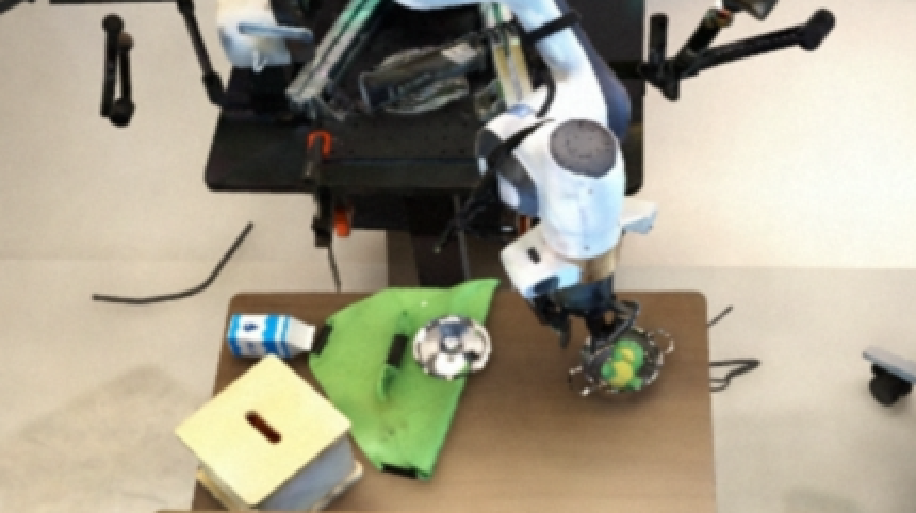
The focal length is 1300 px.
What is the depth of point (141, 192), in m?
2.830
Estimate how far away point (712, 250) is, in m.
2.635
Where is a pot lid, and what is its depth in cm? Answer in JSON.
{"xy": [456, 337], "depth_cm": 166.4}
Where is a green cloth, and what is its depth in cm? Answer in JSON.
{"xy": [375, 390], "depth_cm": 163.3}
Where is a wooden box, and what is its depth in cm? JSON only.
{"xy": [252, 482], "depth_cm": 145.8}
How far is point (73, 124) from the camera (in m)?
2.957
